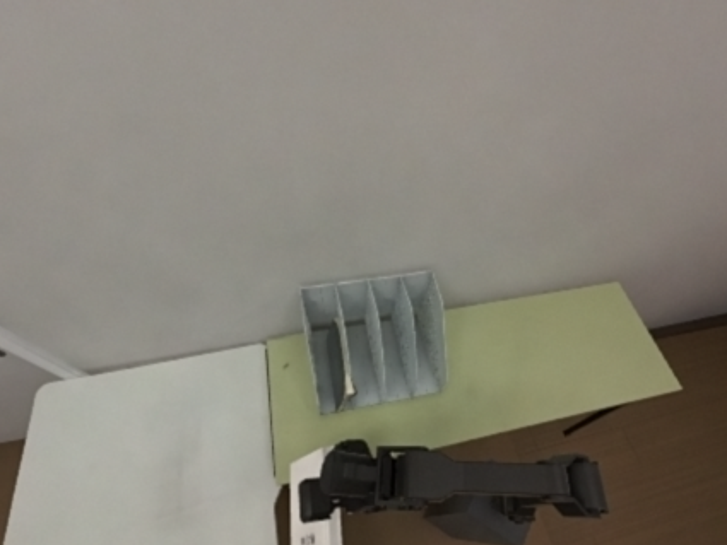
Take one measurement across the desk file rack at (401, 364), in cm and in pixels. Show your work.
Real size ≈ 36.9 cm
Edge pixels: (308, 351), (444, 333)
Size in the image = √((444 − 308)² + (351 − 333)²) = 137 px
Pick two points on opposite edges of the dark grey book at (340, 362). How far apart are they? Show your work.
Real size ≈ 21.8 cm
Edge pixels: (334, 319), (346, 402)
Size in the image = √((346 − 334)² + (402 − 319)²) = 84 px
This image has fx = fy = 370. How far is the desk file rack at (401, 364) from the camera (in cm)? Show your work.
Depth = focal length × real size / size in the image = 370 × 36.9 / 137 = 99.7 cm
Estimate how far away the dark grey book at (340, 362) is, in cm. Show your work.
Depth = focal length × real size / size in the image = 370 × 21.8 / 84 = 96.0 cm
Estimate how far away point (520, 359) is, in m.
1.116
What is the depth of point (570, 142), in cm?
71.5
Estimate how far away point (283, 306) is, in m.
0.965
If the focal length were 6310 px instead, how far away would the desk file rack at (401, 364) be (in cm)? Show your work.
Depth = focal length × real size / size in the image = 6310 × 36.9 / 137 = 1699.6 cm
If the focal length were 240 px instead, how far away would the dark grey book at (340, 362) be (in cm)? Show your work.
Depth = focal length × real size / size in the image = 240 × 21.8 / 84 = 62.3 cm
